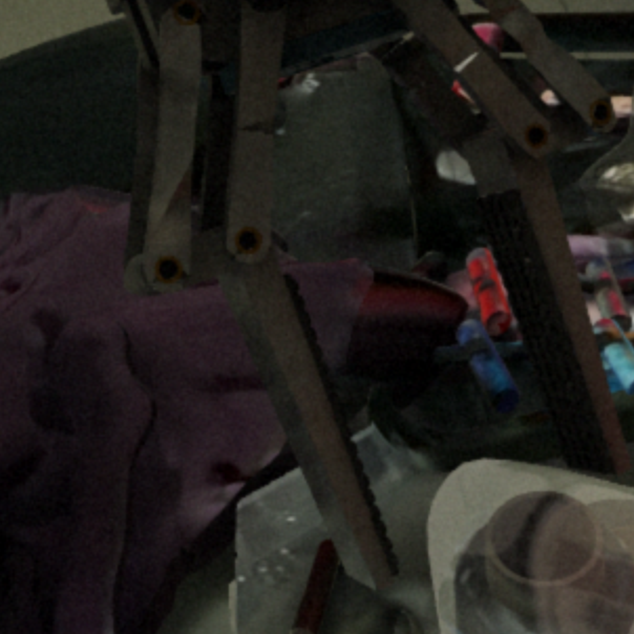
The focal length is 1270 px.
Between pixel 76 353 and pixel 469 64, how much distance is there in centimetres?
20.2

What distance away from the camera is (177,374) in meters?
0.459

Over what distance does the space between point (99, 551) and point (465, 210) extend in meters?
0.255

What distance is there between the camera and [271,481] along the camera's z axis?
45.9 centimetres

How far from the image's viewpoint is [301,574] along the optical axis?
424 mm

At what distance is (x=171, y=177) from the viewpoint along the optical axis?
0.268m

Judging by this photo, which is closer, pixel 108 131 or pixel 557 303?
pixel 557 303

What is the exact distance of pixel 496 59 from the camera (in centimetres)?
32.2

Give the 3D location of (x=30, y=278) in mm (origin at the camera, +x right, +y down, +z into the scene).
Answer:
(-114, -15, 508)

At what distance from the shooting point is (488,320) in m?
0.491

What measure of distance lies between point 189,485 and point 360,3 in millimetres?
217

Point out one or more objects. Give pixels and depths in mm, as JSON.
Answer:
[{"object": "bright red bar", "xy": [485, 297], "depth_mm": 502}, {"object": "light blue cylinder", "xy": [628, 360], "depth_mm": 443}]

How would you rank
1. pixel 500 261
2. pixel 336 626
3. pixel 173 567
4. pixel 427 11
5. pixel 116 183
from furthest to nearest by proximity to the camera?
pixel 116 183, pixel 173 567, pixel 336 626, pixel 500 261, pixel 427 11

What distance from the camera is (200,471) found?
45.3 cm

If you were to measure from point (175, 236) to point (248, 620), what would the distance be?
0.615 ft

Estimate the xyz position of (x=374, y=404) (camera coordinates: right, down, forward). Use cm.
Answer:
(2.1, 3.2, 46.5)

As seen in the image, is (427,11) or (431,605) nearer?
(427,11)

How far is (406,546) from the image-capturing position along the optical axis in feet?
1.401
